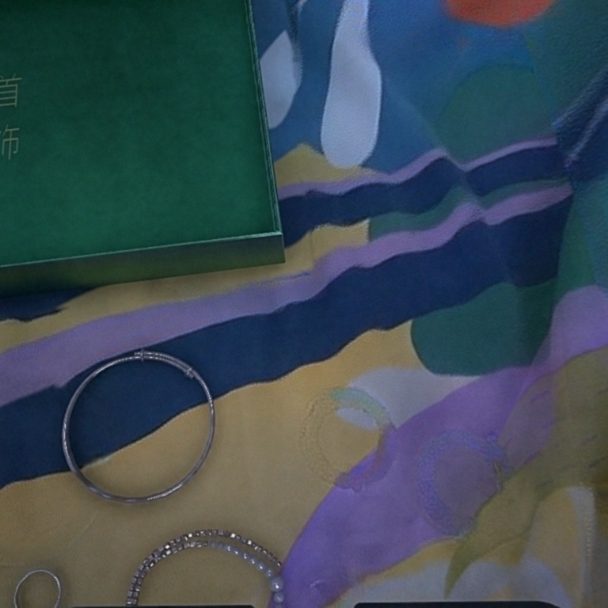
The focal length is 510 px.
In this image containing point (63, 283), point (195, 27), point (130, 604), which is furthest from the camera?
point (195, 27)

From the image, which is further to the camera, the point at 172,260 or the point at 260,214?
the point at 260,214

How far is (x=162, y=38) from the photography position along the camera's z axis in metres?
0.305

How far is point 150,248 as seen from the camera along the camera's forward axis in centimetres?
22.6

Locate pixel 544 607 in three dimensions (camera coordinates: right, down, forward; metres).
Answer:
(0.021, 0.026, 0.044)

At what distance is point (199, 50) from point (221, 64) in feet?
0.057

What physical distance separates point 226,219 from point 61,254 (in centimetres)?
8.6

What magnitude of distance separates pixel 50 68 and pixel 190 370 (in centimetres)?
20.4

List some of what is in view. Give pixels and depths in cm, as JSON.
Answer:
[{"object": "silver beaded jewellery", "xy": [156, 559], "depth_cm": 21.5}, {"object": "thin silver bangle", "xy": [149, 355], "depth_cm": 24.2}, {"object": "silver ring", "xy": [17, 606], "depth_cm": 21.0}]

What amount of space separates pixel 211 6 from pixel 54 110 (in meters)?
0.115

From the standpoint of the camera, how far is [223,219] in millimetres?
266

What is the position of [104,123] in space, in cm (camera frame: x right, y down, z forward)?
(-11.3, -10.2, 28.6)

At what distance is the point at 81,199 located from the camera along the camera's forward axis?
27.0 centimetres

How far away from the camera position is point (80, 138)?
0.282 meters

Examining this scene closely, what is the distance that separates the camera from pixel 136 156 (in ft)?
0.915

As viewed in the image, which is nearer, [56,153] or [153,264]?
[153,264]

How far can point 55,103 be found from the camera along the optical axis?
290 mm

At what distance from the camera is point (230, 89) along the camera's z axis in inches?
11.53
